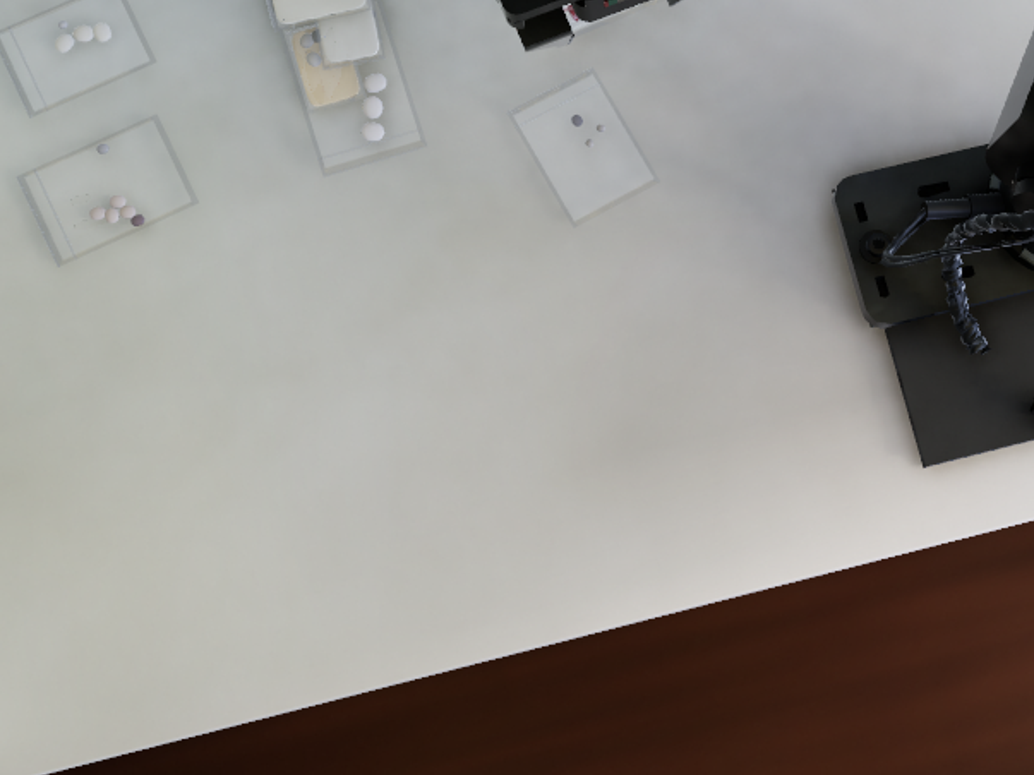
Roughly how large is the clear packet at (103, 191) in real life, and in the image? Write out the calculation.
Actual span: about 6.7 cm
Edge pixels: (36, 222), (177, 158)
Apparent span = sqrt((177 - 36)^2 + (222 - 158)^2) = 155 px
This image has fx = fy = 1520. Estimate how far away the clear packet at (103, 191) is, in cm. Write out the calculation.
Distance from the camera = focal length * actual span / apparent span = 1520 * 6.7 / 155 = 65.7 cm
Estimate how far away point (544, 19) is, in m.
0.603
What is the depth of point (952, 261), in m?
0.643
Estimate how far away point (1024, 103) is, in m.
0.544
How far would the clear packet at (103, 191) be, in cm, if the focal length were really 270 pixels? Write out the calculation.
Distance from the camera = focal length * actual span / apparent span = 270 * 6.7 / 155 = 11.7 cm
